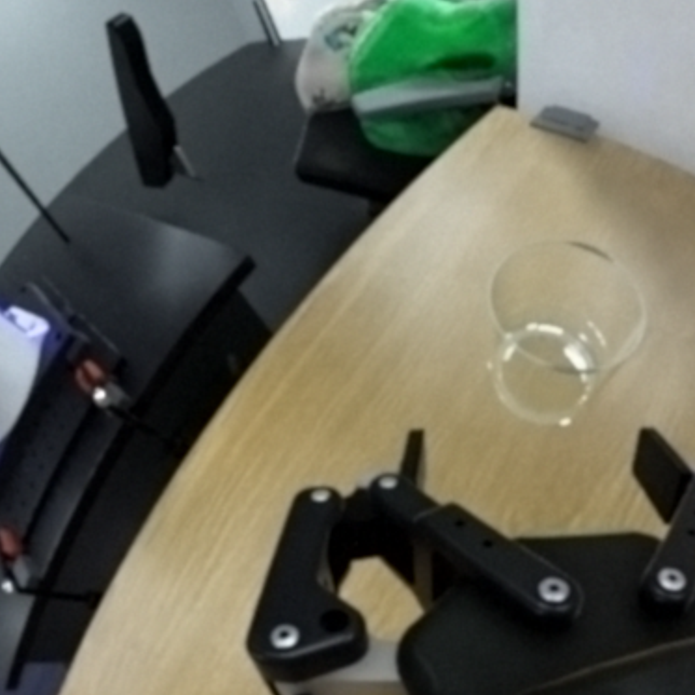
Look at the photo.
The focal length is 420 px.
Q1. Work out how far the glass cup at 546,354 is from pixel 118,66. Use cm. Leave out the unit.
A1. 150.2

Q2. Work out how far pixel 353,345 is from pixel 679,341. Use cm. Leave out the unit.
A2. 24.6

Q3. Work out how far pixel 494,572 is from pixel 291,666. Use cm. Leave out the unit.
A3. 4.2

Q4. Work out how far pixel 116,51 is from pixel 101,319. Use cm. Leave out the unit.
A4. 111.5

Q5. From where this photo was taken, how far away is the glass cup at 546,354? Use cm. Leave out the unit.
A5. 25.3

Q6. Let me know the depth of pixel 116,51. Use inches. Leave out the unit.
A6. 37.4

